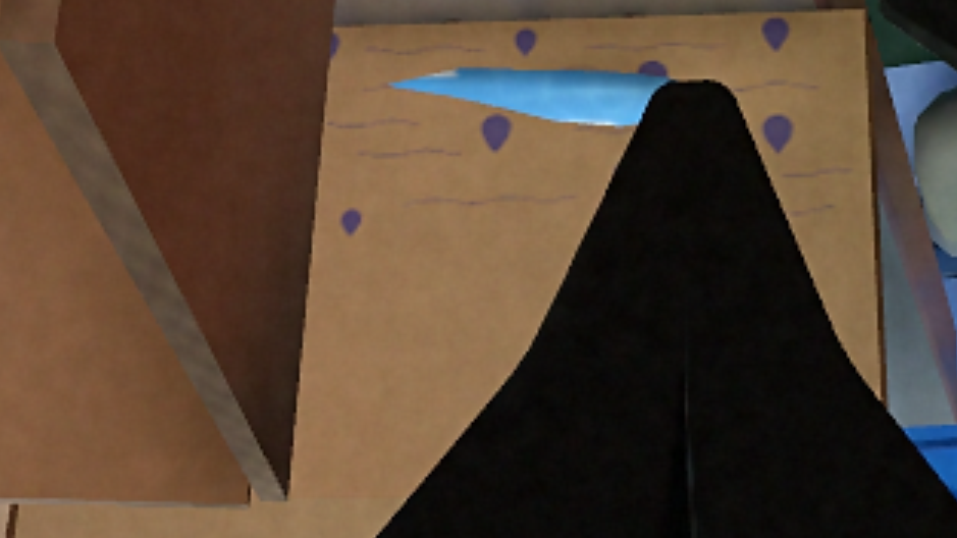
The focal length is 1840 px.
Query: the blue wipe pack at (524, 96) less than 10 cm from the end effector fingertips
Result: no
